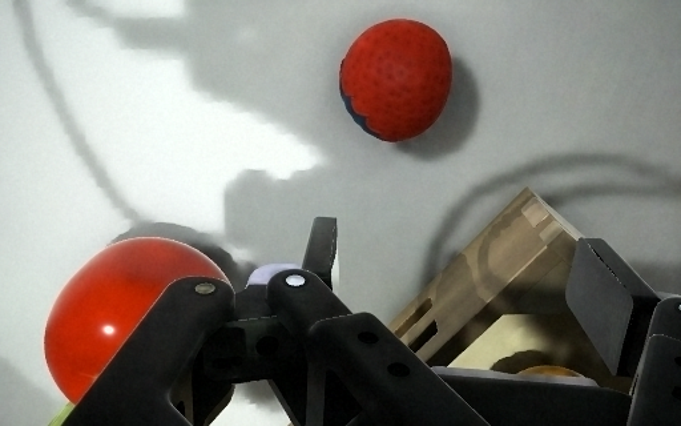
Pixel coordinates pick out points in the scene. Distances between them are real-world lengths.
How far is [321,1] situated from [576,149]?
12.7 centimetres

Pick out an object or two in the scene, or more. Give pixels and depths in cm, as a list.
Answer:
- small red fruit (411, 53): 19.7 cm

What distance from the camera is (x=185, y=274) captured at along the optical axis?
0.225 meters

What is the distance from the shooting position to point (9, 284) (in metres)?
0.284

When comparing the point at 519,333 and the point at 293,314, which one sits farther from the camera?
the point at 519,333

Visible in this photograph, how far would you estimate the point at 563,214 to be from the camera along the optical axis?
0.258m

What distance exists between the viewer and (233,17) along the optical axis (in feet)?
0.767

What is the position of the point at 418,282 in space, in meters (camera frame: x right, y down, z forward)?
(0.038, 0.034, 0.274)

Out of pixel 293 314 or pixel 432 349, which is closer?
pixel 293 314

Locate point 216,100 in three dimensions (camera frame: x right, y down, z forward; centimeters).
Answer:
(-5.4, -4.9, 24.6)

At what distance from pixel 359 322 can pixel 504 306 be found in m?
0.134

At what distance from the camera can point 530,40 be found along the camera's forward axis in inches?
9.12

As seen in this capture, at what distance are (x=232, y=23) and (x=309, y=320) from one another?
167 millimetres

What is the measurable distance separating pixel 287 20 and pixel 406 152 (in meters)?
0.075

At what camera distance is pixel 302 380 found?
0.409 ft

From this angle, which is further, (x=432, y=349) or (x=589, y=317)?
(x=432, y=349)

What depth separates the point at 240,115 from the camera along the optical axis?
248mm

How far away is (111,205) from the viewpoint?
0.874 feet
